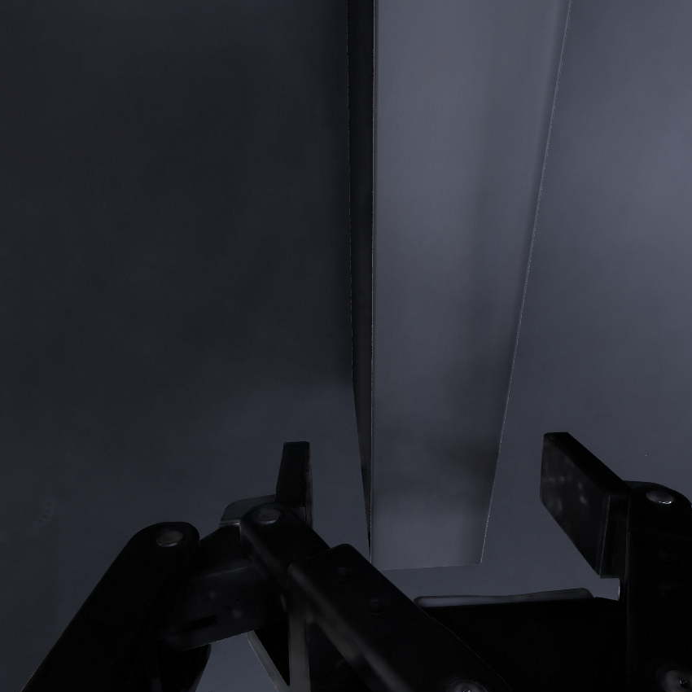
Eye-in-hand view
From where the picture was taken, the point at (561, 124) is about 19.9 centimetres away.
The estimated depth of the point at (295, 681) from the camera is 9.8 centimetres.
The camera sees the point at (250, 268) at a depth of 22.2 centimetres.
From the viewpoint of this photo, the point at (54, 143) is 19.5 centimetres away.
